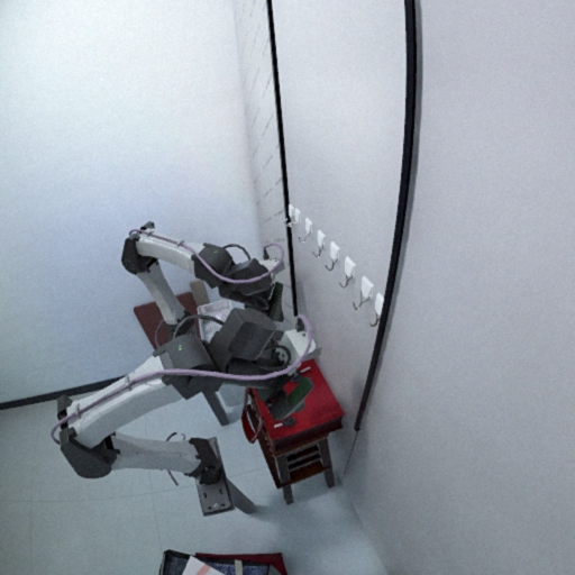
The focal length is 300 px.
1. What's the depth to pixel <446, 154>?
about 8.9 inches
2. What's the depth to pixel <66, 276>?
about 41.5 inches
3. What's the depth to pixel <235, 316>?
about 16.4 inches
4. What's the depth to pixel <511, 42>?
about 4.5 inches
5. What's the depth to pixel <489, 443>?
about 9.6 inches
